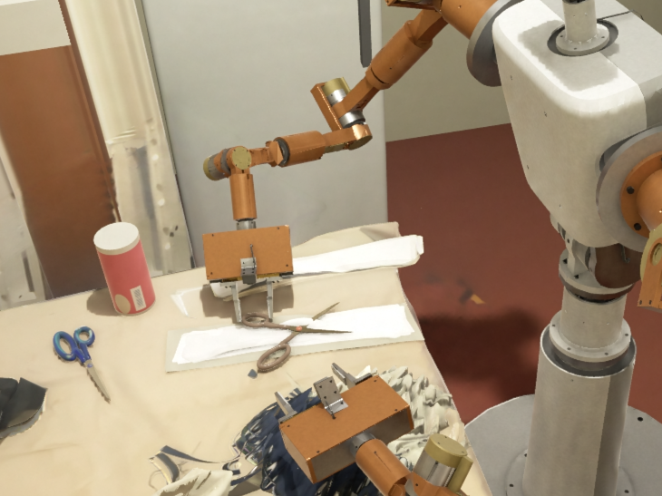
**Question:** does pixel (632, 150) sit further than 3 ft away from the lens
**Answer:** yes

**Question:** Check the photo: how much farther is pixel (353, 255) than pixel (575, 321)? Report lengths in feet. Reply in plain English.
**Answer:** Compared with pixel (575, 321), pixel (353, 255) is farther from the lens by 0.9 ft.

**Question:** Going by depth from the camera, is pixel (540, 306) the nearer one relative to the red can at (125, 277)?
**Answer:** no

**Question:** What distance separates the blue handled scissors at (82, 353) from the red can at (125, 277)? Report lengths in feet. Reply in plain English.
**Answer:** The red can at (125, 277) lies at a distance from the blue handled scissors at (82, 353) of about 0.5 ft.

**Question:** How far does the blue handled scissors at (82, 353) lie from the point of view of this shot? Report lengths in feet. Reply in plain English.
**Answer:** The photo places the blue handled scissors at (82, 353) at a depth of 5.4 ft.

